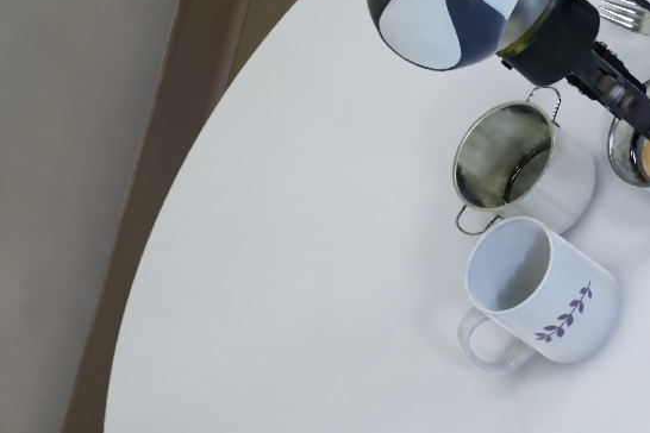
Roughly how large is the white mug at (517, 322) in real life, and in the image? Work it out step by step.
True size ≈ 12.4 cm
Opposite edges: (482, 370), (574, 247)
Size in pixels = √((574 − 482)² + (370 − 247)²) = 154 px
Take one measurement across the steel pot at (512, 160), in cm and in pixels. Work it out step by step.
True size ≈ 11.0 cm
Opposite edges: (453, 161), (592, 159)
Size in pixels = √((592 − 453)² + (161 − 159)²) = 139 px
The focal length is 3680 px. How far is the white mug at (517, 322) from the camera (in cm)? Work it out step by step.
Distance from the camera = focal length × true size ÷ size in pixels = 3680 × 12.4 ÷ 154 = 296.3 cm
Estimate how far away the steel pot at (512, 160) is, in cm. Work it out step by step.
Distance from the camera = focal length × true size ÷ size in pixels = 3680 × 11.0 ÷ 139 = 291.2 cm
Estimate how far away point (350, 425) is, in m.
2.938
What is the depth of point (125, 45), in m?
4.154
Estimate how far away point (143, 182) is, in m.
4.166
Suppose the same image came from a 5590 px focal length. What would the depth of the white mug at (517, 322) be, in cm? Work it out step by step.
Distance from the camera = focal length × true size ÷ size in pixels = 5590 × 12.4 ÷ 154 = 450.1 cm
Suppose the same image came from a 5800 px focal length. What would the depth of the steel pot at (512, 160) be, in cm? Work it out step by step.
Distance from the camera = focal length × true size ÷ size in pixels = 5800 × 11.0 ÷ 139 = 459.0 cm
